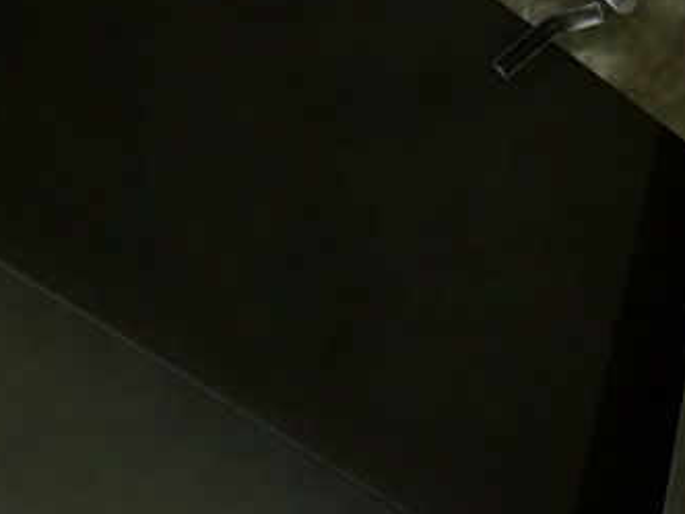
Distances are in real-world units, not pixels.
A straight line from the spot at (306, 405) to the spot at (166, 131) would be 0.06 m long.
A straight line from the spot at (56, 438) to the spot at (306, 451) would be 0.05 m long.
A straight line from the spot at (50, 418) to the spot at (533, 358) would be 0.09 m long.
